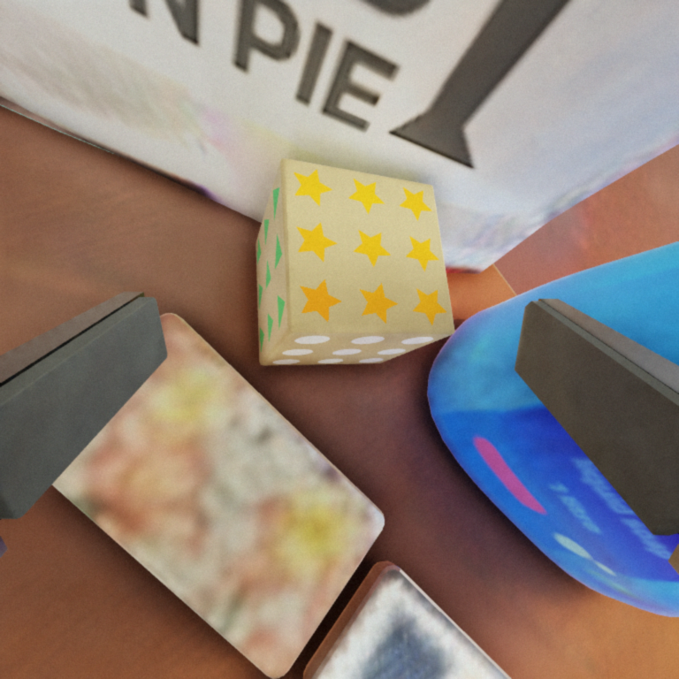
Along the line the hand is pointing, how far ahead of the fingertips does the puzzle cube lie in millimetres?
24 millimeters

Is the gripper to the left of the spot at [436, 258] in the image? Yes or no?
Yes

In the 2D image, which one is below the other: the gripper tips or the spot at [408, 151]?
The gripper tips

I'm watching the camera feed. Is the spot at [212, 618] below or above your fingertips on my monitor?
Below

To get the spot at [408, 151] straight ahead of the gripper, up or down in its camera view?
Up

